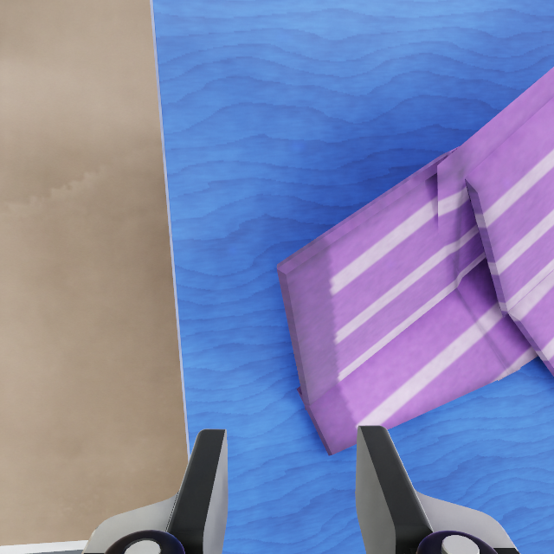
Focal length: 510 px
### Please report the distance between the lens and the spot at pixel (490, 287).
191 mm

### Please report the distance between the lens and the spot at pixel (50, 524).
273 mm

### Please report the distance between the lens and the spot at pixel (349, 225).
127 mm

